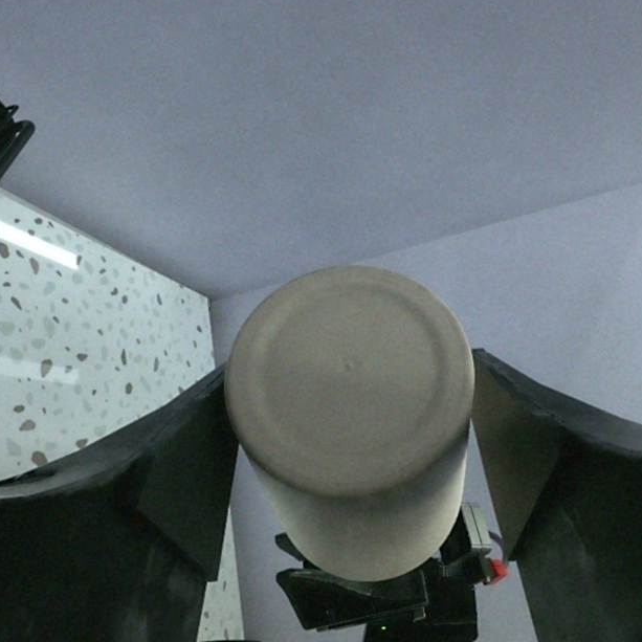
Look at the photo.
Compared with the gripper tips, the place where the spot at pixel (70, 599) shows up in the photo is lower.
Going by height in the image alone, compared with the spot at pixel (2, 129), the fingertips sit lower.
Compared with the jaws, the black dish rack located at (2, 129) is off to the left.
